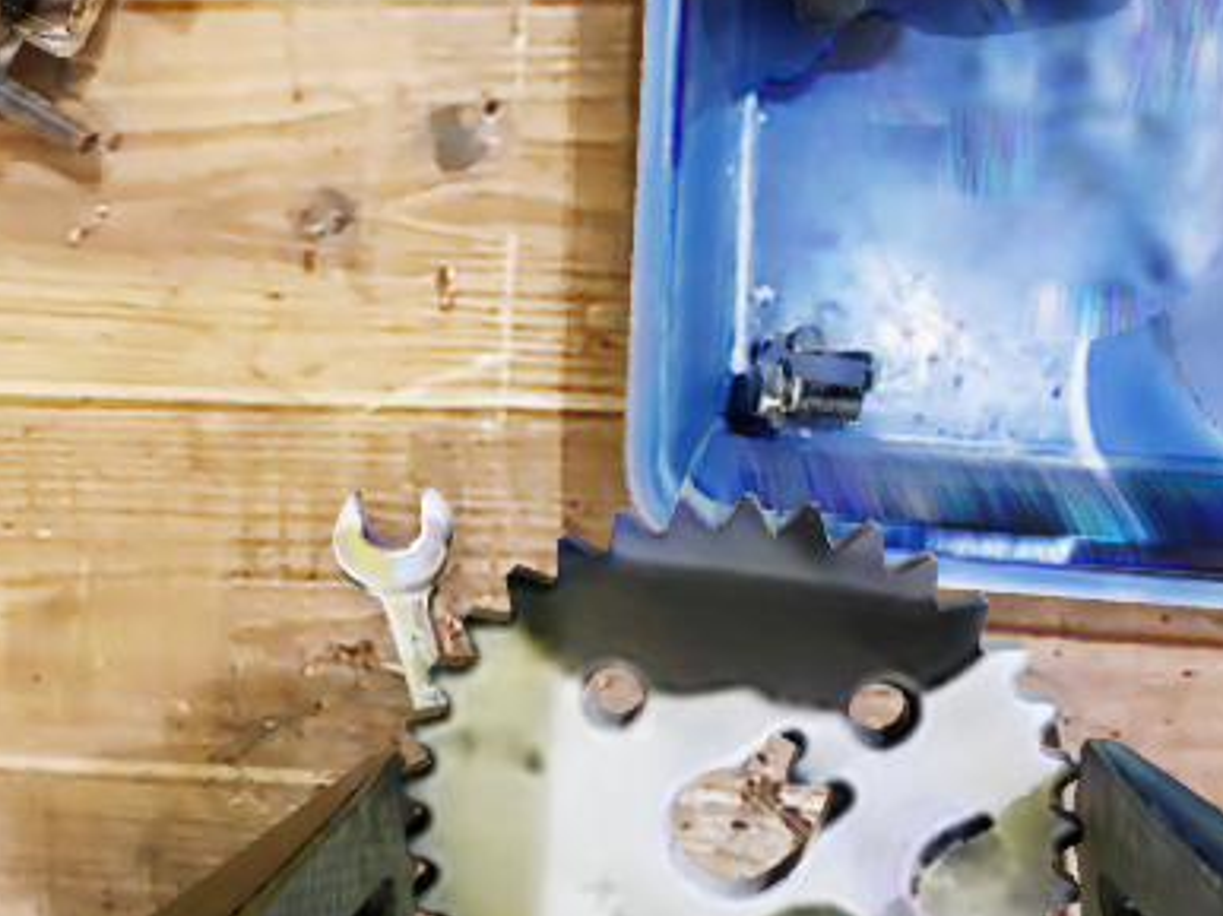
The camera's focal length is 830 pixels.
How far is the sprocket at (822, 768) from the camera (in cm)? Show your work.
Actual span ≈ 7.1 cm
Edges: (403, 768), (1080, 768)
Span in pixels = 1080 - 403 = 677 px
Distance from the camera = focal length · actual span / span in pixels = 830 · 7.1 / 677 = 8.7 cm
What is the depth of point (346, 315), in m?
0.20
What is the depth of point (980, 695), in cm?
8.5
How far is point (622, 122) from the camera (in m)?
0.19
